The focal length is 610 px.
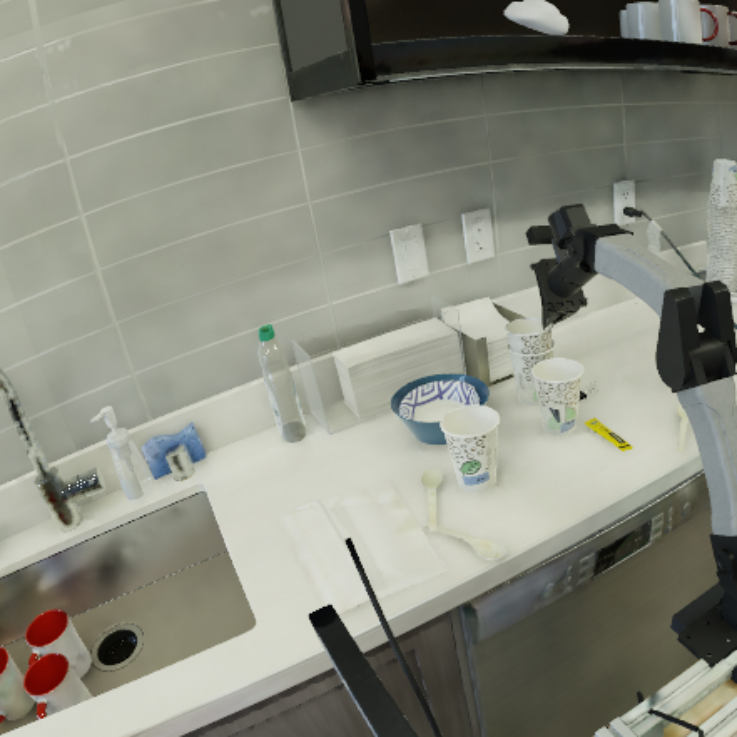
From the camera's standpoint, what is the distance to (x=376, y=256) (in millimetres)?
1223

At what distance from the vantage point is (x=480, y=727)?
37.13 inches

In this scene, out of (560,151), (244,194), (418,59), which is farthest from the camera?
(560,151)

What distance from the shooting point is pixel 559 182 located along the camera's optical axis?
1.329 m

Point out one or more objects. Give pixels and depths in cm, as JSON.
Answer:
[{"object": "blue sponge", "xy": [156, 458], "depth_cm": 113.1}]

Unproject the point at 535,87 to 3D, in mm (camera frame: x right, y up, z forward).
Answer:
(342, 625, 1222)

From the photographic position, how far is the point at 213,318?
1.132 m

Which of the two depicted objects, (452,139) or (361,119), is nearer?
(361,119)

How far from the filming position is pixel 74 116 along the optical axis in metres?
0.911

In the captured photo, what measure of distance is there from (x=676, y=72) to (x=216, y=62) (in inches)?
44.65

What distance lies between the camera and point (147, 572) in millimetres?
1110

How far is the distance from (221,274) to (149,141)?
0.923ft

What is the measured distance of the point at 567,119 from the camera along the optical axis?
1.279 metres

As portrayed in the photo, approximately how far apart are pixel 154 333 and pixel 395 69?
0.627 m

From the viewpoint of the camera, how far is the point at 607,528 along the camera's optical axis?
84.9 centimetres

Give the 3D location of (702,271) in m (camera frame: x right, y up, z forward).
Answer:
(0.944, 0.306, 1.572)

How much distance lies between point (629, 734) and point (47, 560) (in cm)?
101.5

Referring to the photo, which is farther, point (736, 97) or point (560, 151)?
point (736, 97)
